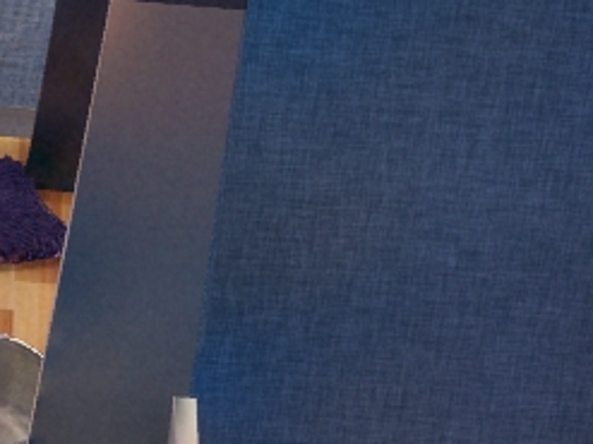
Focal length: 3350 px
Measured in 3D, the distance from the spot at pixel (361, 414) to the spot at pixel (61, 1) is 0.46 m.
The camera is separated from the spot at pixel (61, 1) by 2.09 m.
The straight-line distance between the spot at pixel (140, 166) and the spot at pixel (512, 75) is 0.55 m.
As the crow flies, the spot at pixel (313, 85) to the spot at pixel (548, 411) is 0.32 m.
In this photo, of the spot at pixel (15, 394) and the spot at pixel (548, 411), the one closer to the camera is the spot at pixel (15, 394).
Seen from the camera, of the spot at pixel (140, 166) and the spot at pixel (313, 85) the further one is the spot at pixel (313, 85).
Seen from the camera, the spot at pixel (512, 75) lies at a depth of 2.26 m.
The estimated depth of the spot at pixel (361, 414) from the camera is 2.39 m.
